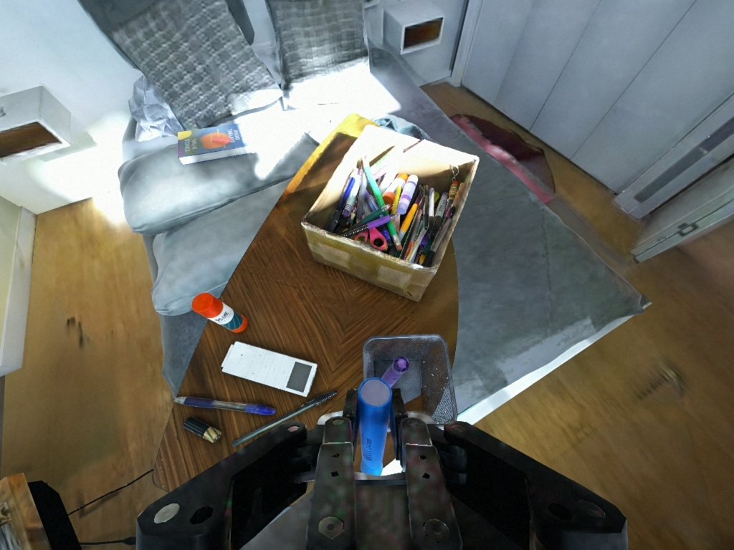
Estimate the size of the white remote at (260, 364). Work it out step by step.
True size: about 12.9 cm
Opposite edges: (228, 355), (312, 380)
Size in the image = sqrt((312 - 228)^2 + (380 - 355)^2) = 88 px
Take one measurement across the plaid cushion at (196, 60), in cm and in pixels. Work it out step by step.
True size: about 45.8 cm
Opposite edges: (154, 87), (242, 33)
Size in the image = sqrt((242 - 154)^2 + (87 - 33)^2) = 103 px
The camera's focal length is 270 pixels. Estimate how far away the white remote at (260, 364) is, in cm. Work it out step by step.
Distance from the camera = focal length * true size / size in the image = 270 * 12.9 / 88 = 39.6 cm
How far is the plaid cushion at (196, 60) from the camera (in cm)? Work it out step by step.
Distance from the camera = focal length * true size / size in the image = 270 * 45.8 / 103 = 120.1 cm
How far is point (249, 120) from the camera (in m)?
1.399
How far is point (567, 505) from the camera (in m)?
0.074
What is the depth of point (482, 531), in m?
0.072
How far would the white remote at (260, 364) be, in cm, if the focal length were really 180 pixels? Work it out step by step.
Distance from the camera = focal length * true size / size in the image = 180 * 12.9 / 88 = 26.4 cm
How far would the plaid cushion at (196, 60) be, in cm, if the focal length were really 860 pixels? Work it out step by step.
Distance from the camera = focal length * true size / size in the image = 860 * 45.8 / 103 = 382.4 cm
